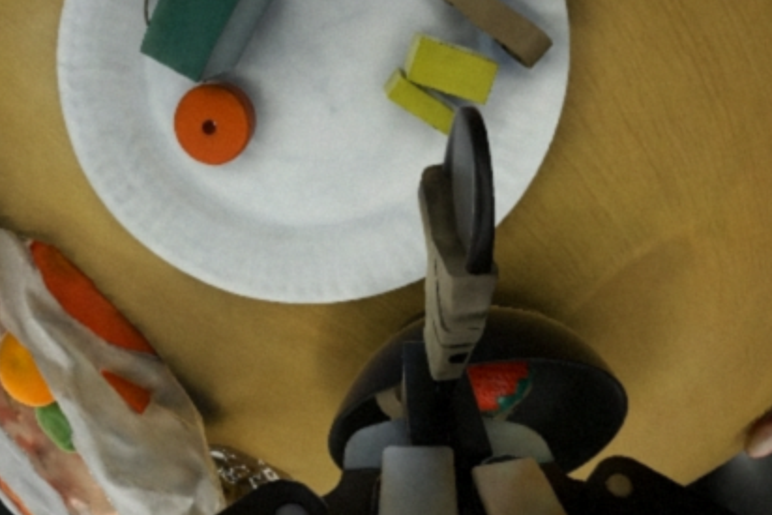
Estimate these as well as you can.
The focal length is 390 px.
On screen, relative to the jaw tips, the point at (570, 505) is lower.
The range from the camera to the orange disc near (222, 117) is 14.4 cm.
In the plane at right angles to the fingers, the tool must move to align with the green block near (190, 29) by 7.4 cm to the left and 9.5 cm up.
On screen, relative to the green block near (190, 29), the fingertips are lower.
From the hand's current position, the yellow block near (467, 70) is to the right.
